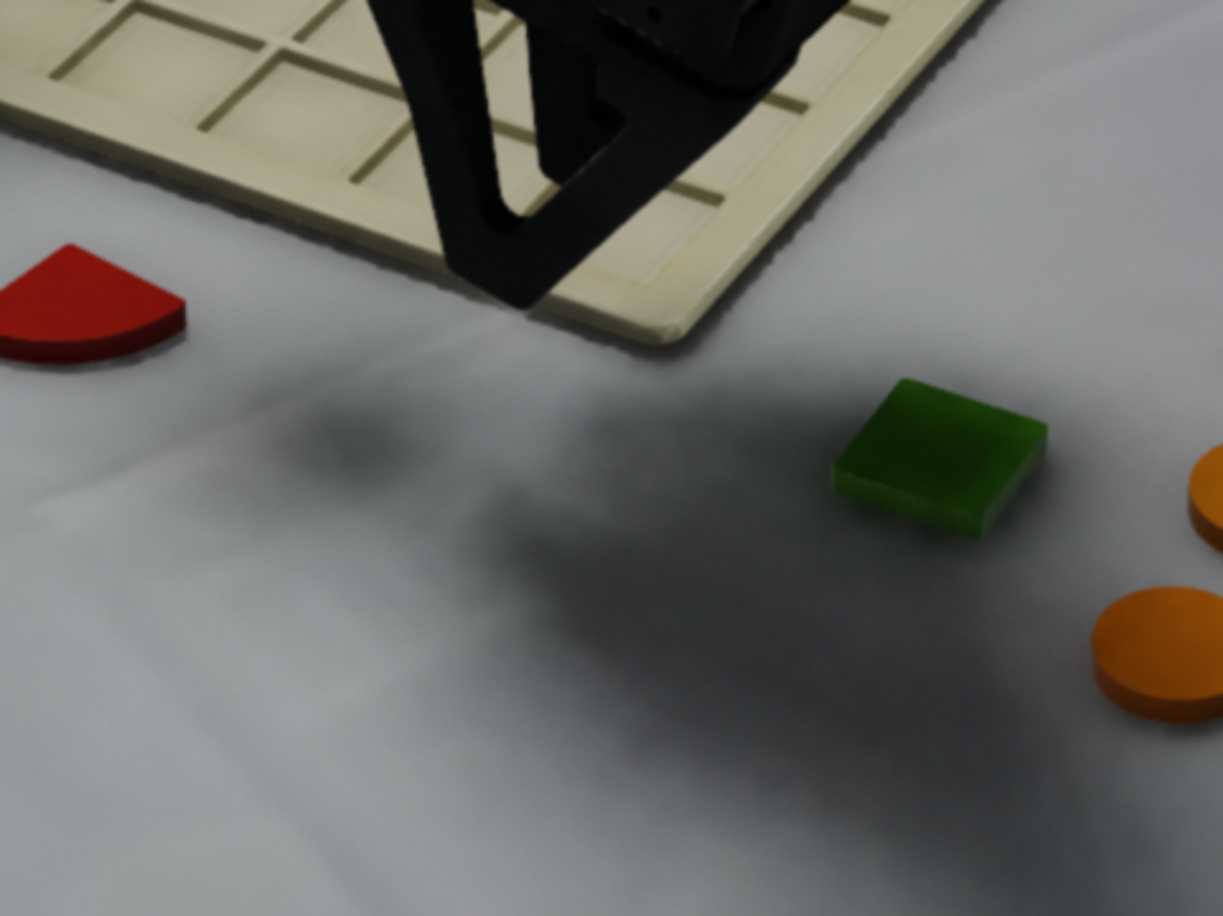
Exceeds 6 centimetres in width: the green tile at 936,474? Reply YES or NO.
NO
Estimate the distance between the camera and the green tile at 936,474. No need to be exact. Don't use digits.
Eighty-six centimetres
